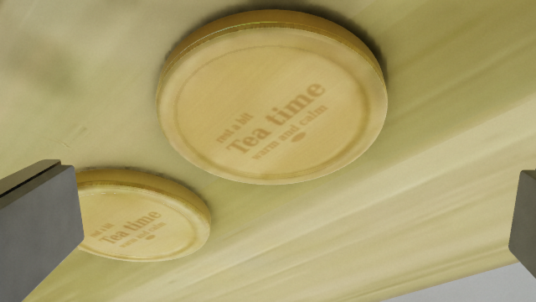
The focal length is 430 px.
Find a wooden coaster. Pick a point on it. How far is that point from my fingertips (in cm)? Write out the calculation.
Where the fingertips would meet: pixel (288, 206), depth ≈ 8.9 cm
Wooden coaster: pixel (244, 111), depth ≈ 14.0 cm
Forward = object depth − fingertip depth = 14.0 − 8.9 = 5.1 cm
Right of the fingertips ≈ -1.2 cm
Down from the fingertips ≈ -2.4 cm
Total distance = √(forward² + right² + down²) = √(5.1² + (-1.2)² + (-2.4)²) = 5.8 cm
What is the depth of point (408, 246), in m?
0.238
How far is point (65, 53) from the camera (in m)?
0.132
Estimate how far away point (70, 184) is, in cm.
8.8
